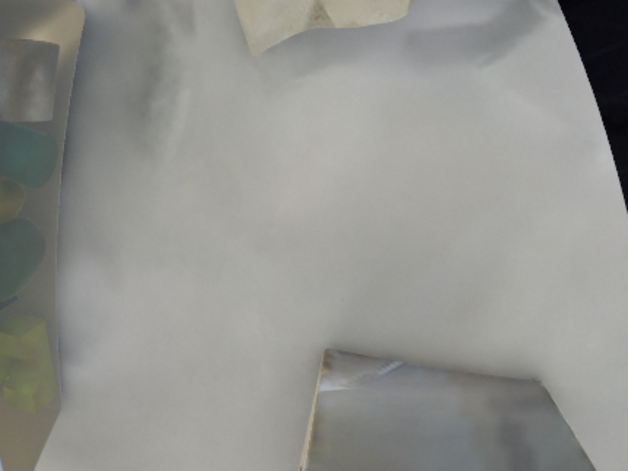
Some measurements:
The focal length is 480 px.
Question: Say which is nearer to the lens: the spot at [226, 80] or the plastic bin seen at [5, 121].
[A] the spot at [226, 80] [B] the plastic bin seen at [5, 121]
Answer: B

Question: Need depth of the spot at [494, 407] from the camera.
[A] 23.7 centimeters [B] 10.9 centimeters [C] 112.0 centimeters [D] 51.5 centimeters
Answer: A

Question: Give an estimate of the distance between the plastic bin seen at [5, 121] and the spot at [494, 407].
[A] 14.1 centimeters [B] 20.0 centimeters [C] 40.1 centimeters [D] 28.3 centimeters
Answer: D

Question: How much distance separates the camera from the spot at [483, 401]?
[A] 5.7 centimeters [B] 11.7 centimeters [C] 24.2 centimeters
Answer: C

